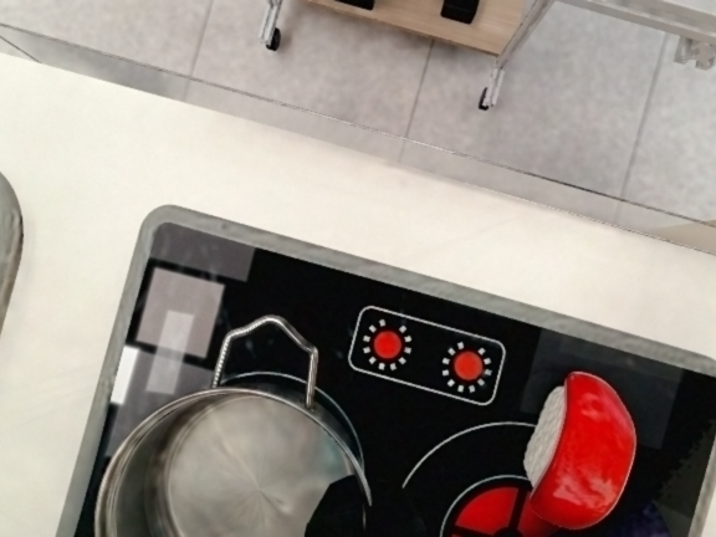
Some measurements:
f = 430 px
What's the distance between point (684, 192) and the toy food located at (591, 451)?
0.946 metres
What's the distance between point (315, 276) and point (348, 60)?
0.809 metres
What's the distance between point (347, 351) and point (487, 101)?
0.744 metres
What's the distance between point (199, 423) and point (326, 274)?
0.082 metres
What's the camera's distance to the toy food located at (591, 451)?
0.161 metres
